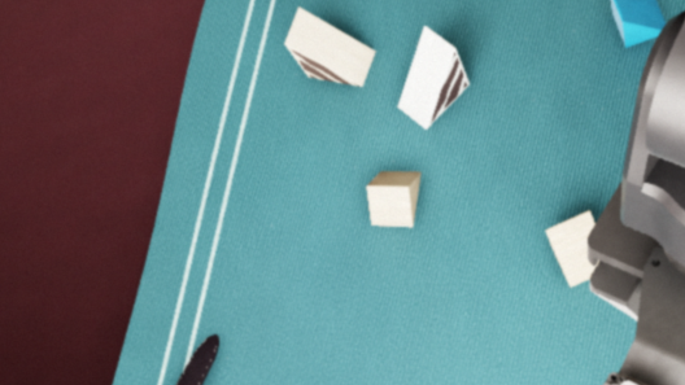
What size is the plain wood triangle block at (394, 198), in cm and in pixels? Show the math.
Actual span ≈ 3.0 cm
Edges: (368, 198), (417, 198)
Span in the image = 417 - 368 = 49 px
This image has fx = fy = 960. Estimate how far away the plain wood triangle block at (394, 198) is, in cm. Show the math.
Distance = focal length × actual span / span in the image = 960 × 3.0 / 49 = 58.8 cm
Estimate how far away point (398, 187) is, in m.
0.58
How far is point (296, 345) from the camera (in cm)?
58.7
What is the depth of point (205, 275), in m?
0.61
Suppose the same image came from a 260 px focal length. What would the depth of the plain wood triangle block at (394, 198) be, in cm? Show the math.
Distance = focal length × actual span / span in the image = 260 × 3.0 / 49 = 15.9 cm
